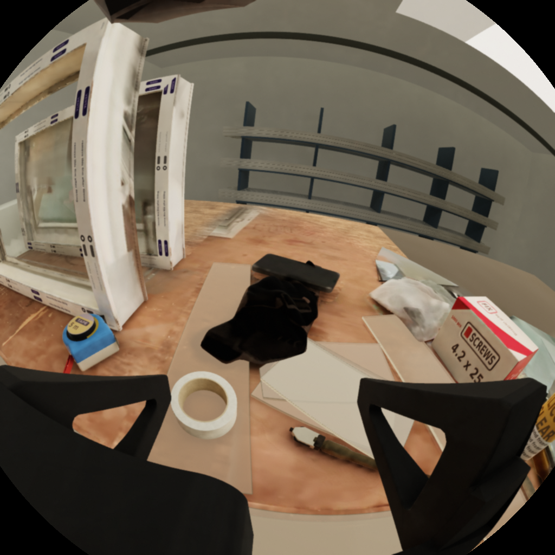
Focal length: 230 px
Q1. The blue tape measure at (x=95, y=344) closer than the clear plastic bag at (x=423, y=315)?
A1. Yes

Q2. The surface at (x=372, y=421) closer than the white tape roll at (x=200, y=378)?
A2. Yes

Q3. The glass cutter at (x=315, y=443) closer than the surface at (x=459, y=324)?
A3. Yes

